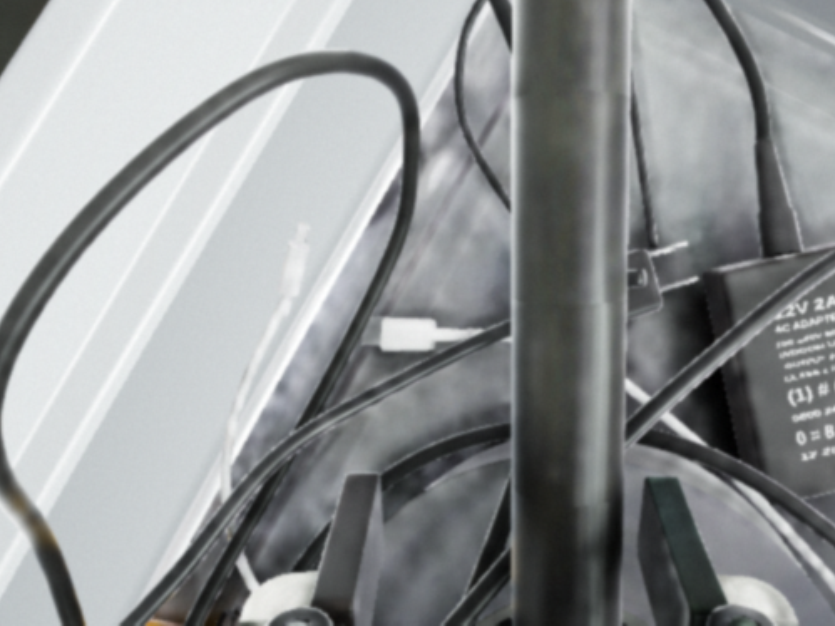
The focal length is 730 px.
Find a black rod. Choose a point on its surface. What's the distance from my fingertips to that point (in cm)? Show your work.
Where the fingertips would meet: at (505, 494), depth ≈ 16.3 cm
Black rod: at (553, 491), depth ≈ 15.0 cm
Forward = object depth − fingertip depth = 15.0 − 16.3 = -1.3 cm
Right of the fingertips ≈ 0.9 cm
Down from the fingertips ≈ -0.4 cm
Distance = √(forward² + right² + down²) = √((-1.3)² + 0.9² + (-0.4)²) = 1.6 cm
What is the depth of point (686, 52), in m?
0.288
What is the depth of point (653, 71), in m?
0.287
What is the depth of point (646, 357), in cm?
27.4
